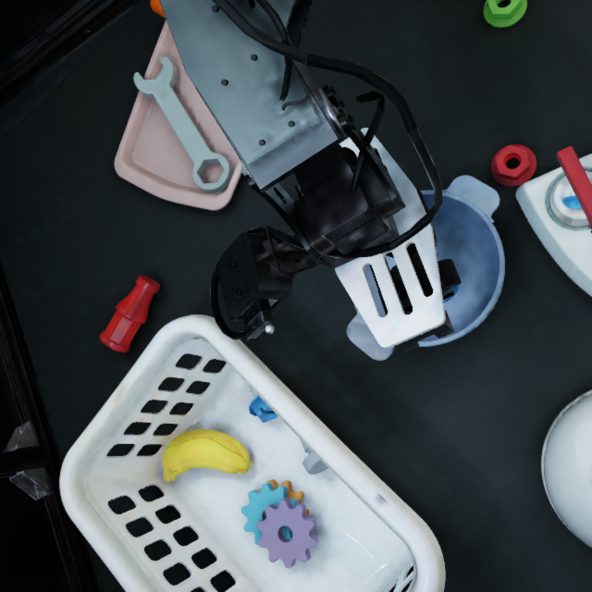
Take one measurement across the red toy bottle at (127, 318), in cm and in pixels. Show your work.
Real span ~ 7.8 cm
Edge pixels: (110, 348), (151, 279)
Apparent span = sqrt((151 - 110)**2 + (348 - 279)**2) = 80 px
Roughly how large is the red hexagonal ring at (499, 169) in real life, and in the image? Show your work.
Real span ~ 3.4 cm
Edge pixels: (491, 165), (536, 165)
Apparent span = 536 - 491 = 45 px
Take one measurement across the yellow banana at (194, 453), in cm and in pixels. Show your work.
Real span ~ 7.9 cm
Edge pixels: (162, 457), (246, 449)
Apparent span = sqrt((246 - 162)**2 + (457 - 449)**2) = 84 px
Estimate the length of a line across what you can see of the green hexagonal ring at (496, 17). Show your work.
Real span ~ 3.3 cm
Edge pixels: (484, 13), (524, 13)
Apparent span = 524 - 484 = 40 px
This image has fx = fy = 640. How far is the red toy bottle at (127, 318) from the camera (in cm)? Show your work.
Depth = focal length * real span / apparent span = 640 * 7.8 / 80 = 62.4 cm
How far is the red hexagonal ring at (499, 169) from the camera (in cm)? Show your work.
Depth = focal length * real span / apparent span = 640 * 3.4 / 45 = 48.4 cm
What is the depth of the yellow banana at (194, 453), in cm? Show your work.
Depth = focal length * real span / apparent span = 640 * 7.9 / 84 = 60.2 cm
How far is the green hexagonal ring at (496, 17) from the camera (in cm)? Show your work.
Depth = focal length * real span / apparent span = 640 * 3.3 / 40 = 52.8 cm
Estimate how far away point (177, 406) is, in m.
0.618
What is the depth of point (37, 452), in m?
0.641
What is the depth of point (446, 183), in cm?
54.1
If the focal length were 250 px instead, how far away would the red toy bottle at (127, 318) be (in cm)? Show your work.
Depth = focal length * real span / apparent span = 250 * 7.8 / 80 = 24.4 cm
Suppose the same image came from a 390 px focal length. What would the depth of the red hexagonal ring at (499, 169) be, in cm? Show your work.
Depth = focal length * real span / apparent span = 390 * 3.4 / 45 = 29.5 cm
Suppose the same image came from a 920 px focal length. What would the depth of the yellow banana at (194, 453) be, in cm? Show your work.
Depth = focal length * real span / apparent span = 920 * 7.9 / 84 = 86.5 cm
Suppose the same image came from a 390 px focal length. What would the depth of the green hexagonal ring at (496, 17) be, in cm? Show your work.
Depth = focal length * real span / apparent span = 390 * 3.3 / 40 = 32.2 cm
